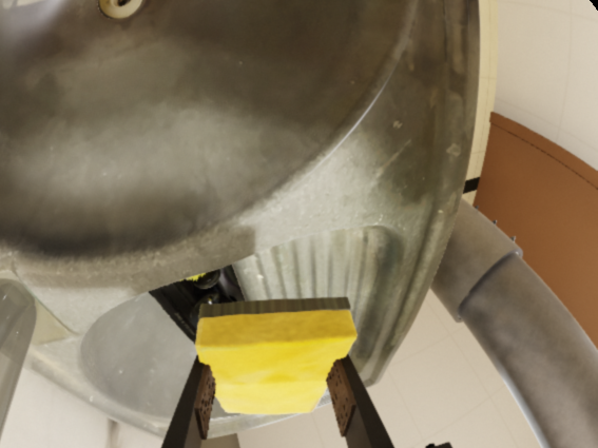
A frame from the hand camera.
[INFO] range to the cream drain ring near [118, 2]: 23.8 cm
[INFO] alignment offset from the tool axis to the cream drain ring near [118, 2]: left: 19.0 cm, up: 33.3 cm
